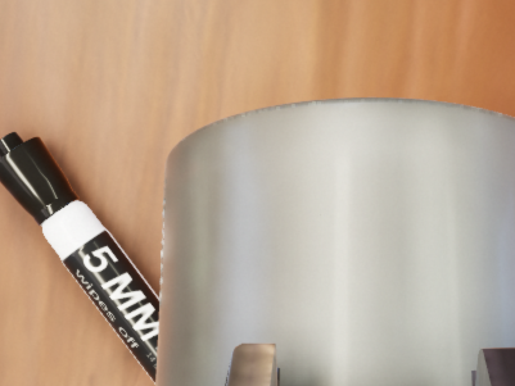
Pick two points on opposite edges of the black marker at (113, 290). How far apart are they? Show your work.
Physical size ≈ 1.7 cm
Endpoints: (95, 305), (139, 271)
Size in pixels = √((139 - 95)² + (305 - 271)²) = 56 px
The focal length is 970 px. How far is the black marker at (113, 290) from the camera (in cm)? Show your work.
Depth = focal length · physical size / size in pixels = 970 · 1.7 / 56 = 29.4 cm
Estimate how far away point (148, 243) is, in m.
0.320
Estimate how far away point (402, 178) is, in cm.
17.6
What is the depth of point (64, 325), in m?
0.323
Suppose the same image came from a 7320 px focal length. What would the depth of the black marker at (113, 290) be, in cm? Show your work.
Depth = focal length · physical size / size in pixels = 7320 · 1.7 / 56 = 222.2 cm
